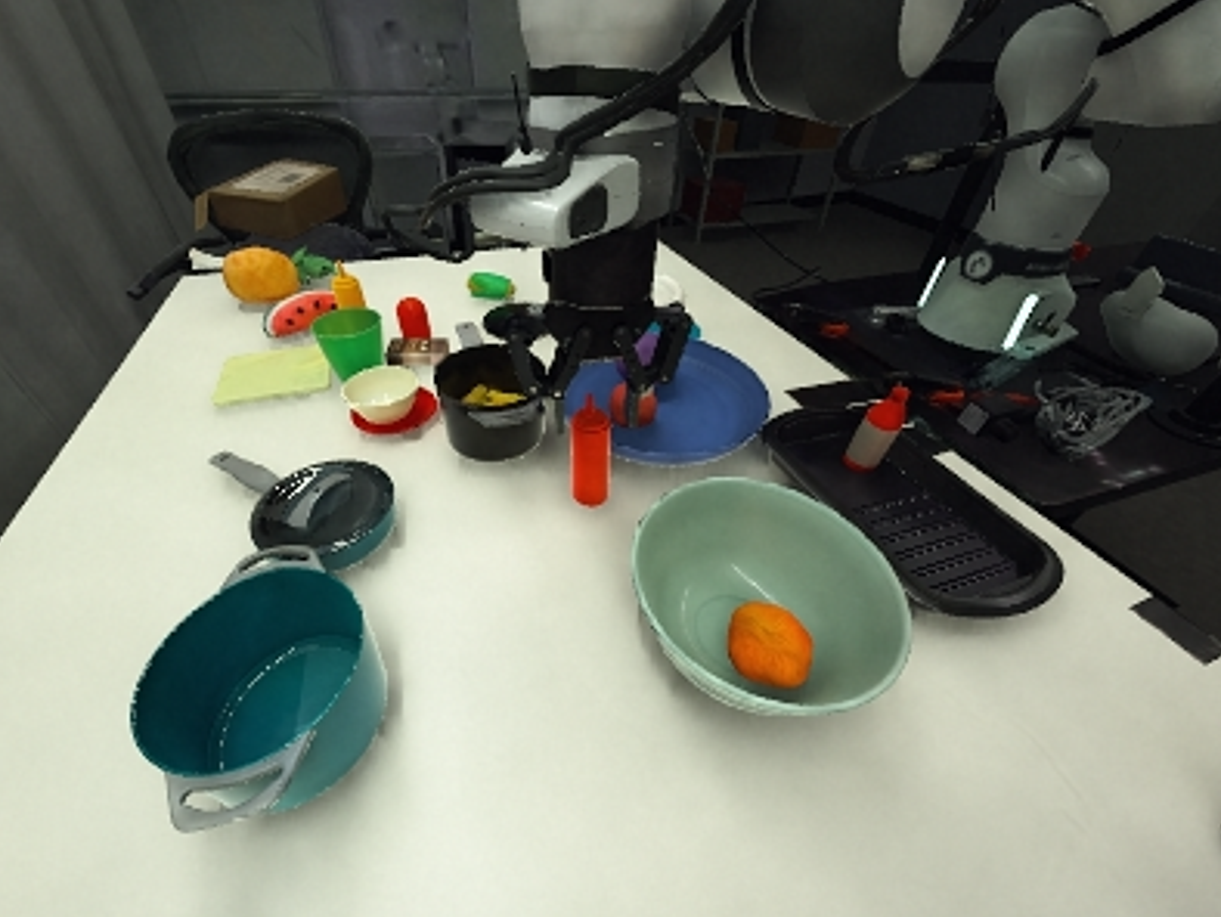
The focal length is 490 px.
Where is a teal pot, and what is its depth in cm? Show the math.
Pixel: (202, 701)
Endpoints: (213, 595), (305, 802)
Span in the image = √((305 − 213)² + (802 − 595)²) = 227 px
Actual span ≈ 13.0 cm
Distance = focal length × actual span / span in the image = 490 × 13.0 / 227 = 28.1 cm
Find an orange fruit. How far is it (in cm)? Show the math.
Pixel: (760, 627)
Endpoints: (728, 644), (811, 644)
Span in the image = 811 − 728 = 83 px
Actual span ≈ 5.1 cm
Distance = focal length × actual span / span in the image = 490 × 5.1 / 83 = 30.1 cm
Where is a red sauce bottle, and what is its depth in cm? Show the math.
Pixel: (890, 410)
Endpoints: (854, 470), (904, 387)
Span in the image = √((904 − 854)² + (470 − 387)²) = 97 px
Actual span ≈ 9.6 cm
Distance = focal length × actual span / span in the image = 490 × 9.6 / 97 = 48.5 cm
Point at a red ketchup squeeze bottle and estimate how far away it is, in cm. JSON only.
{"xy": [590, 425], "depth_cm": 41.1}
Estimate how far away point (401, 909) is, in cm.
25.2
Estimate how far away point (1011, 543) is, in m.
0.424
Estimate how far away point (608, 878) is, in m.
0.263
